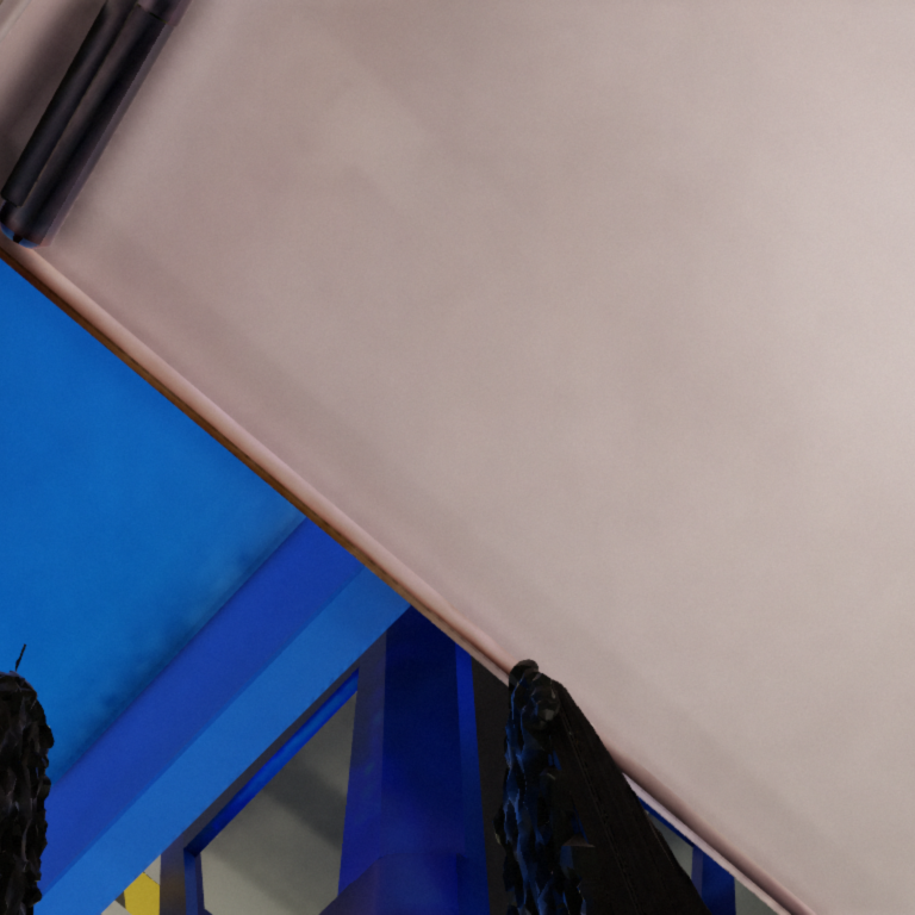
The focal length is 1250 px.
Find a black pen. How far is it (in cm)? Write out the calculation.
Position in the image: (32, 188)
Opposite edges: (54, 92), (116, 128)
Span in the image = sqrt((116 - 54)**2 + (128 - 92)**2) = 72 px
Physical span ~ 1.3 cm
Distance from the camera = focal length * physical span / span in the image = 1250 * 1.3 / 72 = 22.6 cm
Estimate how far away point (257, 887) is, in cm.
123.2
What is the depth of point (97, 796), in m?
0.354
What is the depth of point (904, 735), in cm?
24.6
